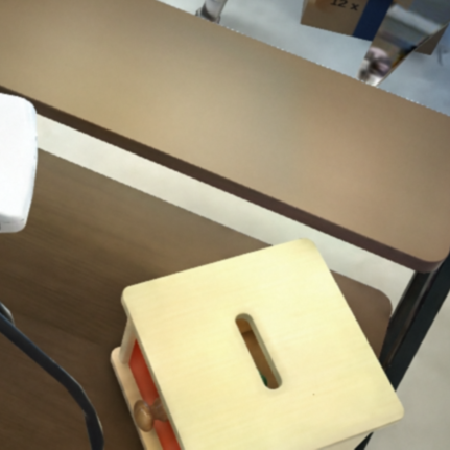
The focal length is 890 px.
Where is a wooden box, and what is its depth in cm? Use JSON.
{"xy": [169, 312], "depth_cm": 61.1}
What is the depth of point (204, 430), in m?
0.569
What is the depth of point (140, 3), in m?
0.748
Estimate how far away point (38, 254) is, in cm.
74.9
